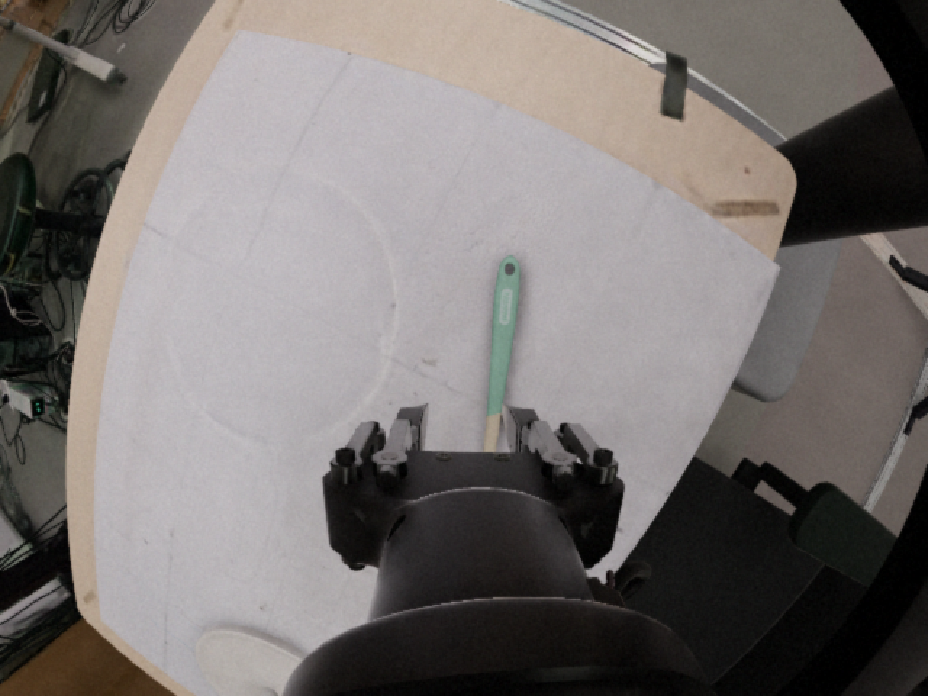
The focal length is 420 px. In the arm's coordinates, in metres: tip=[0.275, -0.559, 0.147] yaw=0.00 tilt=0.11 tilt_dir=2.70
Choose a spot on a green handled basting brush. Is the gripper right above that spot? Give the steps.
Green handled basting brush: at (499, 370)
Where the gripper would land: (470, 388)
Gap right in the picture ≈ 0.019 m
Gap up in the picture ≈ 0.015 m
Picture right, in the arm's axes = (cos(yaw), sin(yaw)) = (cos(0.00), sin(0.00)) = (1.000, 0.000)
Picture up, in the arm's axes = (-sin(yaw), cos(yaw)) = (0.000, 1.000)
Move = gap right × picture right + gap up × picture up = 0.019 × (1.000, 0.000) + 0.015 × (0.000, 1.000) = (0.019, 0.015) m
Target = tip + move = (0.275, -0.559) + (0.019, 0.015) = (0.294, -0.544) m
Distance to move = √(0.019² + 0.015²) = 0.024 m
Lined up (within 0.02 m)? 0.024 ≥ 0.02, so no
